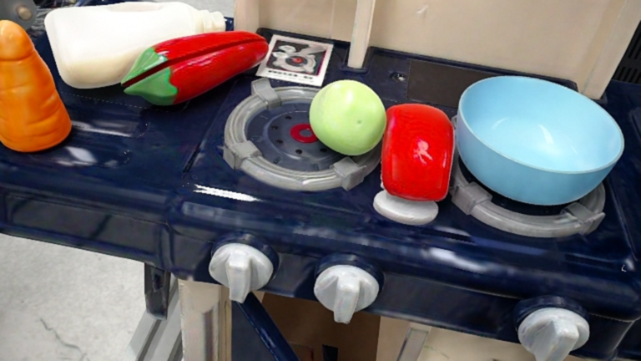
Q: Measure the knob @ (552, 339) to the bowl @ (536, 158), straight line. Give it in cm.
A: 9.2 centimeters
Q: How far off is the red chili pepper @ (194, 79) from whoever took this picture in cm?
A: 29.0 centimeters
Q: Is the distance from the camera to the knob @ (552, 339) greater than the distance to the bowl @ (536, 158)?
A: no
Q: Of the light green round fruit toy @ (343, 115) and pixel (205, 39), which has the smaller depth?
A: the light green round fruit toy @ (343, 115)
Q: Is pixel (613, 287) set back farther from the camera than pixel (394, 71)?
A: no
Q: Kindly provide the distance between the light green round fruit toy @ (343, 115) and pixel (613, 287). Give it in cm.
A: 13.2 centimeters
